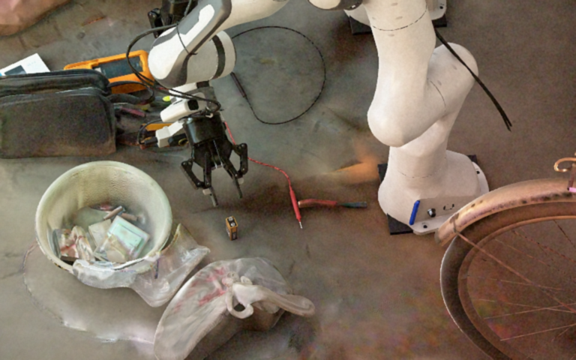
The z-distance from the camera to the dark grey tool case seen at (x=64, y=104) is 450 cm.
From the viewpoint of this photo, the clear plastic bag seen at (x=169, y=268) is 435 cm away.
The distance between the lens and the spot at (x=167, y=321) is 431 cm.
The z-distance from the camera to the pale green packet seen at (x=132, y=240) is 446 cm.
